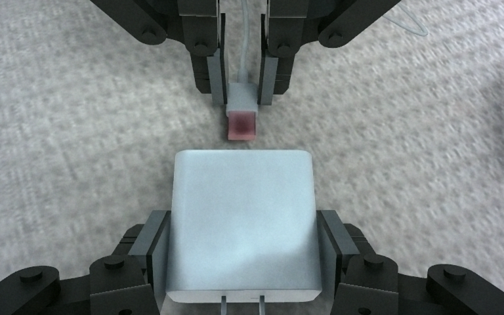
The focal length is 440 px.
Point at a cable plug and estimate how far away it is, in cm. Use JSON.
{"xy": [245, 115], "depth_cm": 19.7}
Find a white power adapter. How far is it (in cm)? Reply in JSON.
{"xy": [231, 214], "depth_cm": 14.5}
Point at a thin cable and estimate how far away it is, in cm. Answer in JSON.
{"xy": [245, 44], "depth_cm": 21.6}
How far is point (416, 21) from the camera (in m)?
0.242
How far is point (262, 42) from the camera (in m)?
0.173
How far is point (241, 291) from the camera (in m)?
0.136
